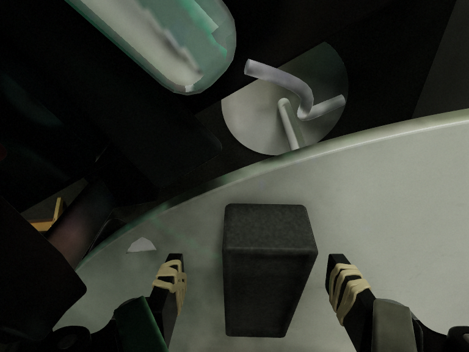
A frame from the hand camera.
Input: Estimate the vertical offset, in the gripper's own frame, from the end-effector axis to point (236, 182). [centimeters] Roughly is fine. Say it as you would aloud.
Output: Up by four centimetres
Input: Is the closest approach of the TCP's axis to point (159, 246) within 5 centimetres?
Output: No
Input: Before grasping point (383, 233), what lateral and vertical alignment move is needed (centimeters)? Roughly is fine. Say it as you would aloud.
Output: Right by nine centimetres; up by zero centimetres
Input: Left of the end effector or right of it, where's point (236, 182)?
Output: Left
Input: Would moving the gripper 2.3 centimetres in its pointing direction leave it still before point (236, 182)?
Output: No
